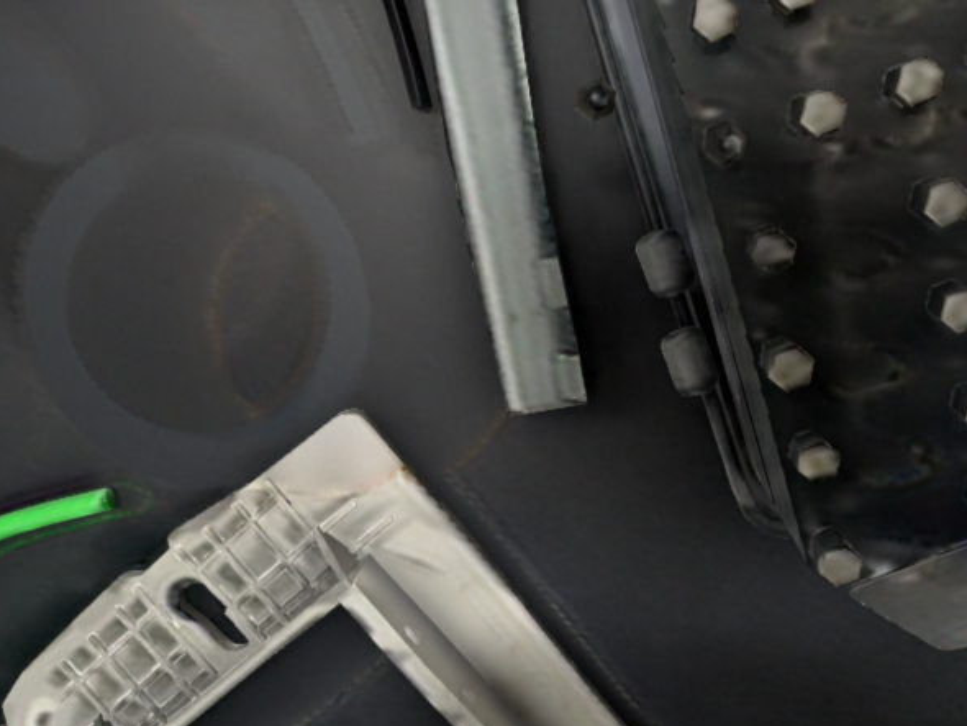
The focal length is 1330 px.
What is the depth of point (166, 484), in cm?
18.3
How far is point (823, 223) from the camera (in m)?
0.13
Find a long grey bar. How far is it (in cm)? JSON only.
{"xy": [523, 287], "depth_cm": 16.4}
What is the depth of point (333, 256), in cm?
17.6
